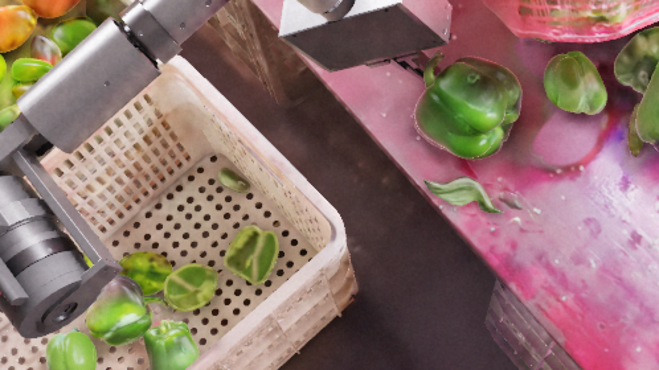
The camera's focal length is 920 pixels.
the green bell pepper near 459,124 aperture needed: 0.103 meters
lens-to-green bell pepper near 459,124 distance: 0.939 meters
